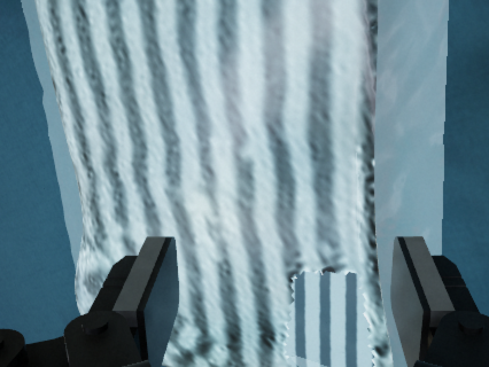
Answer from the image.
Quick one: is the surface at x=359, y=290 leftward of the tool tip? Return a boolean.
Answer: False
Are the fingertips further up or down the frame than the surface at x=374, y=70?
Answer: Down.
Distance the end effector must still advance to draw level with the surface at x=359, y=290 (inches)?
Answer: 3 in.
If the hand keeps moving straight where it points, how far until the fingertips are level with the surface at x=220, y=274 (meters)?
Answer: 0.11 m.
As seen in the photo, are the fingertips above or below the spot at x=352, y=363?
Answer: Above.
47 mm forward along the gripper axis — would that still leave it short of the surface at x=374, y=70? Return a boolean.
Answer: True
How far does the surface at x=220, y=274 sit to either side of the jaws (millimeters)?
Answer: Left: 30 mm.
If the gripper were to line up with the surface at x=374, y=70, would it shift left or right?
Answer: Right.
